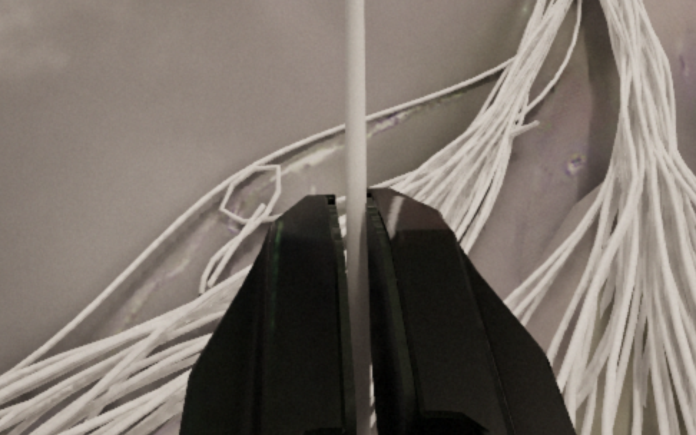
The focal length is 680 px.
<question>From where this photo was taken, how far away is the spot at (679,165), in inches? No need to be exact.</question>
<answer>Close to 14 in.</answer>
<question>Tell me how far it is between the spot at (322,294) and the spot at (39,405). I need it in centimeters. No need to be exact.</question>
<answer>They're about 26 cm apart.</answer>
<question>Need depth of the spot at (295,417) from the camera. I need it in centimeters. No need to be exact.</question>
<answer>6 cm, roughly.</answer>
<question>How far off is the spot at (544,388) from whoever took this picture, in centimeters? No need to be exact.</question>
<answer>It's roughly 7 cm from the lens.</answer>
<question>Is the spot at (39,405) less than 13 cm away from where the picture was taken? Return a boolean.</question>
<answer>False</answer>
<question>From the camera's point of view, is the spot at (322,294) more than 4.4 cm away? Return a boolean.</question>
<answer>True</answer>
